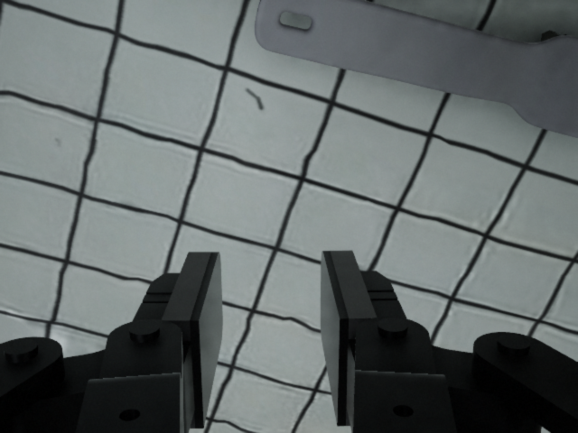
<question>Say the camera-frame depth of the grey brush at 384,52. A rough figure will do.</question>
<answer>25 centimeters</answer>
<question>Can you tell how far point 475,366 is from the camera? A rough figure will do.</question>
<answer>11 centimeters</answer>
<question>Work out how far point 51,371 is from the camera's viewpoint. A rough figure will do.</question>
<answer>11 centimeters</answer>
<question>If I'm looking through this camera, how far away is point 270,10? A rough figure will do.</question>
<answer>24 centimeters</answer>
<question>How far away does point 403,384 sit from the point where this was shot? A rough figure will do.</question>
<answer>9 centimeters</answer>
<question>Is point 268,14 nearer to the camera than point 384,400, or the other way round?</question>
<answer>point 384,400</answer>
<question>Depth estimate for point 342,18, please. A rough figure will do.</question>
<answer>24 centimeters</answer>
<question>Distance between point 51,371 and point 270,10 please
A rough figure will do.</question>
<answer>17 centimeters</answer>
